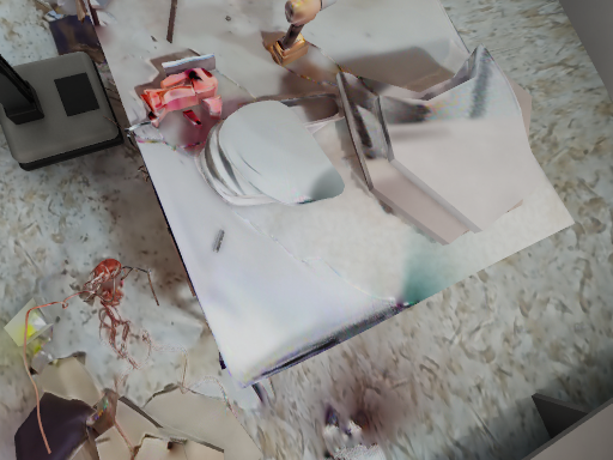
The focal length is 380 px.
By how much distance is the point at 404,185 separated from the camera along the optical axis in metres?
1.160

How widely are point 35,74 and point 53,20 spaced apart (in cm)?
48.7

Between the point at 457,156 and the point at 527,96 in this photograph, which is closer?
the point at 457,156

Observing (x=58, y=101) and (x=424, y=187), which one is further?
(x=58, y=101)

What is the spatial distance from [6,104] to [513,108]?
6.661ft

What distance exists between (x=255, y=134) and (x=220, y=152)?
0.364 ft

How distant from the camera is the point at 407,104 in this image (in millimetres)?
1168

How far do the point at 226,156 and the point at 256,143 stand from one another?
0.308 feet

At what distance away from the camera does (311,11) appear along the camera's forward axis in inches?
41.00

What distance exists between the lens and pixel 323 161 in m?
1.119

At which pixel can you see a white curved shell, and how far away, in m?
(255, 153), 1.079 m

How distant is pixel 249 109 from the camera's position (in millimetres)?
1099

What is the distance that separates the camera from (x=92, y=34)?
2.087m

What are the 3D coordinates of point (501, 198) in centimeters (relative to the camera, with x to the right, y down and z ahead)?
(60.1, -9.8, 117.8)

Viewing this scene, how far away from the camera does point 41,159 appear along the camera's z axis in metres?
1.850

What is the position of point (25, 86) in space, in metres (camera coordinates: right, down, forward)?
(-1.261, -0.642, 1.712)

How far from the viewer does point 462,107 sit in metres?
1.210
